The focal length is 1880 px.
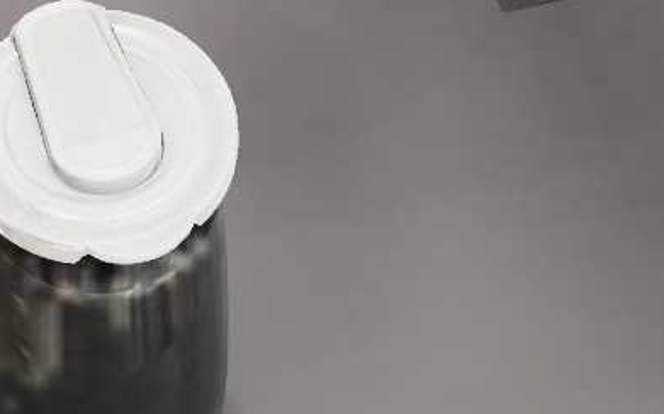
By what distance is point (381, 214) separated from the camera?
2.743 ft

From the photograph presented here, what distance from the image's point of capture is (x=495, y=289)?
0.82 m

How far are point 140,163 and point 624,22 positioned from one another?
0.39 metres

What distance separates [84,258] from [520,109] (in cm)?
34.3

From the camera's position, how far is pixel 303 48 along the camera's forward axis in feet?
2.86

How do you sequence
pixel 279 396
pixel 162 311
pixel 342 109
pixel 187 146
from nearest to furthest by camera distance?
pixel 187 146 < pixel 162 311 < pixel 279 396 < pixel 342 109

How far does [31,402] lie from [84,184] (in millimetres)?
144

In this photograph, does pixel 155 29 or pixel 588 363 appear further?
pixel 588 363

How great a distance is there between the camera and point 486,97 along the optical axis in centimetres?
86.9

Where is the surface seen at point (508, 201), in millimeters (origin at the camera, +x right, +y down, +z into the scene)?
(79, -3, 845)

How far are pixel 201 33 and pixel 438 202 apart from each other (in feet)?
0.45

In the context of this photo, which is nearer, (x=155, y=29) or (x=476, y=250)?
(x=155, y=29)

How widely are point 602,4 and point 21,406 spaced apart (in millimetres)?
363

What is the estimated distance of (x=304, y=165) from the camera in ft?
2.77

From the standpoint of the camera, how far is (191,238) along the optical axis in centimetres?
59.3

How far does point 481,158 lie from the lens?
85.4 centimetres

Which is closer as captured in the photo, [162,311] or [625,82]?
[162,311]

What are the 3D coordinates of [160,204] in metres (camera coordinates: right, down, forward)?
(-0.052, -0.001, 0.564)

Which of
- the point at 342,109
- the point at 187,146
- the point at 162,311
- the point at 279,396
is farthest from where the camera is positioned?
the point at 342,109

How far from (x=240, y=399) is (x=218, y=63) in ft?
0.54

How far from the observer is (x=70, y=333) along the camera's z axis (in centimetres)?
61.8

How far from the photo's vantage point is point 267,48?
34.28 inches

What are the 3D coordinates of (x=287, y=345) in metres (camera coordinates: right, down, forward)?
(-0.019, 0.059, 0.803)
